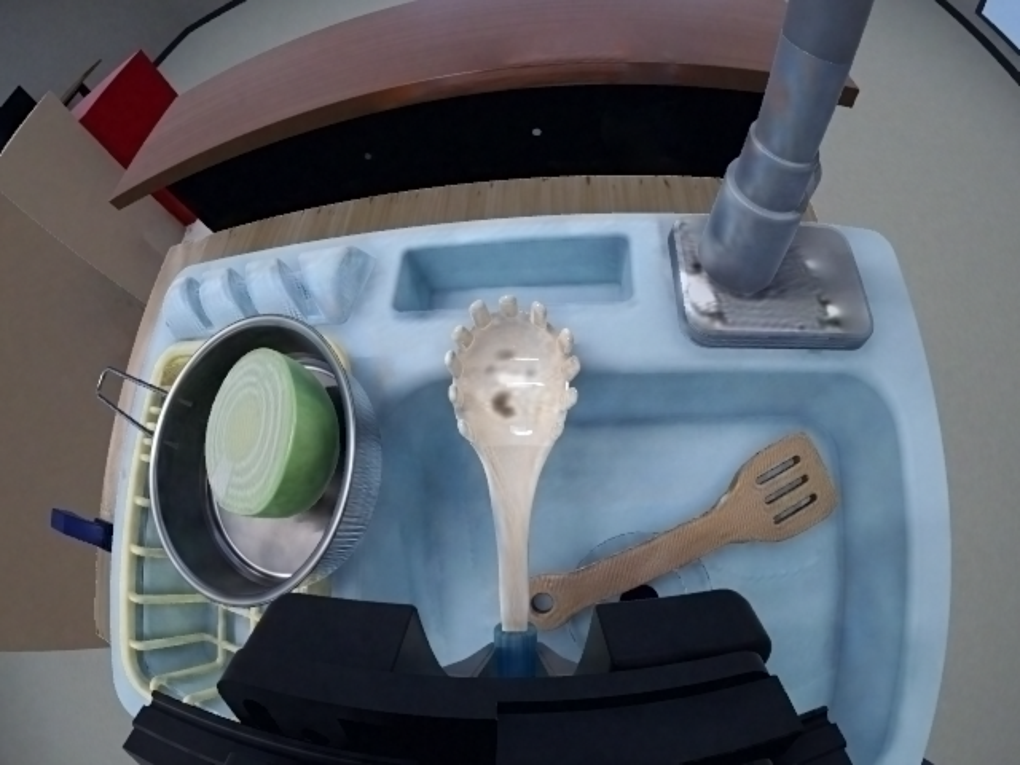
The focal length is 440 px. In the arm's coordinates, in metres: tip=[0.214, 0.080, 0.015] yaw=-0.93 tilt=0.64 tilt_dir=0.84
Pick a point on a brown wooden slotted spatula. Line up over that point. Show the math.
Brown wooden slotted spatula: at (757, 515)
Spot straight below the gripper: (527, 628)
Gap right in the picture ≈ 0.104 m
Gap up in the picture ≈ 0.043 m
Picture right, in the arm's axes = (cos(yaw), sin(yaw)) = (cos(-0.93), sin(-0.93)) = (0.598, -0.802)
Picture up, in the arm's axes = (-sin(yaw), cos(yaw)) = (0.802, 0.598)
Move = gap right × picture right + gap up × picture up = 0.104 × (0.598, -0.802) + 0.043 × (0.802, 0.598) = (0.097, -0.058) m
Goal = tip + move = (0.214, 0.080) + (0.097, -0.058) = (0.311, 0.022) m
Distance to move = √(0.097² + (-0.058)²) = 0.113 m
Lined up before the move (within 0.02 m)? 0.113 ≥ 0.02, so no
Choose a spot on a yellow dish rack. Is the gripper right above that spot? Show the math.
Yellow dish rack: at (129, 574)
Spot straight below the gripper: (527, 628)
Gap right in the picture ≈ -0.190 m
Gap up in the picture ≈ 0.006 m
Picture right, in the arm's axes = (cos(yaw), sin(yaw)) = (cos(-0.93), sin(-0.93)) = (0.598, -0.802)
Picture up, in the arm's axes = (-sin(yaw), cos(yaw)) = (0.802, 0.598)
Move = gap right × picture right + gap up × picture up = -0.190 × (0.598, -0.802) + 0.006 × (0.802, 0.598) = (-0.109, 0.156) m
Goal = tip + move = (0.214, 0.080) + (-0.109, 0.156) = (0.105, 0.236) m
Distance to move = √((-0.109)² + 0.156²) = 0.190 m
Lined up (within 0.02 m)? 0.190 ≥ 0.02, so no
